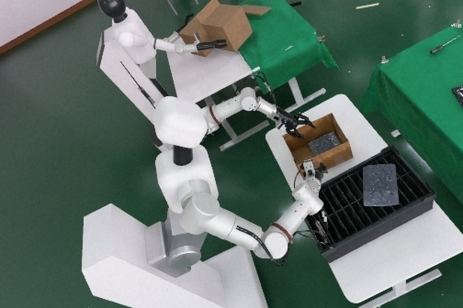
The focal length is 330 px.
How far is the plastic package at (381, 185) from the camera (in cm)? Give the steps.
True size: about 15.2 cm
Endpoints: (362, 185), (396, 185)
Apparent size = 396 - 362 = 34 px
Distance = focal length * true size / apparent size = 330 * 15.2 / 34 = 147.5 cm
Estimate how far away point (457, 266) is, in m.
2.073
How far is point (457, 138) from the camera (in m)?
1.758
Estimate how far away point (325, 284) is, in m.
2.267
